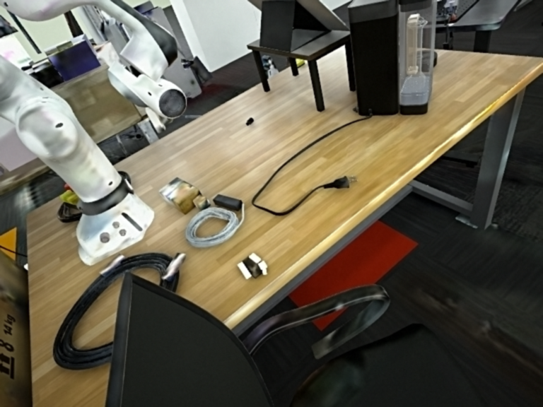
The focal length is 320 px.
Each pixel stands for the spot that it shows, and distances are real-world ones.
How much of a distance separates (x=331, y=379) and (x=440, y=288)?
2.595 feet

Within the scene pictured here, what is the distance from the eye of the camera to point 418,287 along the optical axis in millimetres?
1312

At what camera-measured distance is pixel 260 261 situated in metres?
0.683

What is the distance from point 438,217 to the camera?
154.5 centimetres

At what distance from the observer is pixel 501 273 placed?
4.140 ft

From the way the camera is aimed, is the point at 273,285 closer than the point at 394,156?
Yes

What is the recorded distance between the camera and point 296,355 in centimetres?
125.0

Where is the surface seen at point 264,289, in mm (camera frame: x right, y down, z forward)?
(-13, 171, 630)

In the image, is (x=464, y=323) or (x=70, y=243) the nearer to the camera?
(x=70, y=243)

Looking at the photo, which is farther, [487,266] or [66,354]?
[487,266]

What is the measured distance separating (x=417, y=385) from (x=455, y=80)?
886 mm

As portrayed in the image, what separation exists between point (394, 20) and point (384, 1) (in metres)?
0.050

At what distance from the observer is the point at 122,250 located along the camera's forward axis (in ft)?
2.751

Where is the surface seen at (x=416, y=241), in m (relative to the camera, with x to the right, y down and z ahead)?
(0.679, 0.177, 1.479)

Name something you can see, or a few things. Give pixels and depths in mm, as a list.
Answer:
- black coiled cable [96, 360]: 605 mm
- black stand [318, 47]: 988 mm
- chair [153, 335]: 428 mm
- rectangular block [181, 201]: 851 mm
- water tank [411, 61]: 790 mm

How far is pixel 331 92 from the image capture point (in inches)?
46.59

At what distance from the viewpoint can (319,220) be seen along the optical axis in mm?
722

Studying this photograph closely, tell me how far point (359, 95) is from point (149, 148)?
823mm
